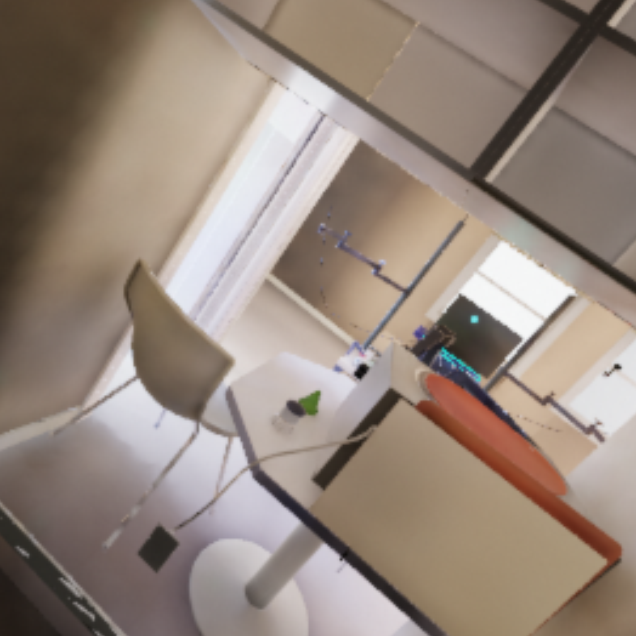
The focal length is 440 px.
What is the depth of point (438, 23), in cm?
96.3
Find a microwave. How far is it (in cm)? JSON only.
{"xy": [353, 430], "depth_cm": 92.8}
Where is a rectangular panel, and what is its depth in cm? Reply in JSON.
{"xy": [445, 498], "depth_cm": 85.2}
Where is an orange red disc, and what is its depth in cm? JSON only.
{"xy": [477, 445], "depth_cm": 84.8}
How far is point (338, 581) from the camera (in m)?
1.889
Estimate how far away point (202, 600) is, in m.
1.426
